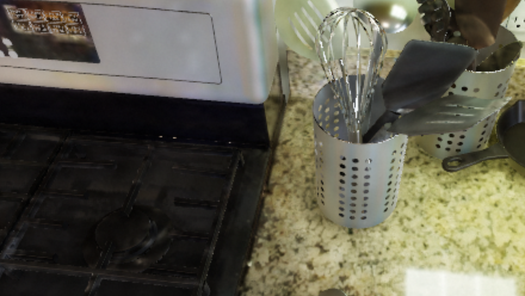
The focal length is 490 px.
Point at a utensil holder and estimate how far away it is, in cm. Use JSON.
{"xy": [337, 205], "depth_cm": 65.9}
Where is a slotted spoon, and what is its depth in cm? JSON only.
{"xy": [288, 0], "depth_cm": 57.1}
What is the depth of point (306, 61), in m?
0.794
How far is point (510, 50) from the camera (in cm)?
61.4
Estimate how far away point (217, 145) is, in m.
0.772
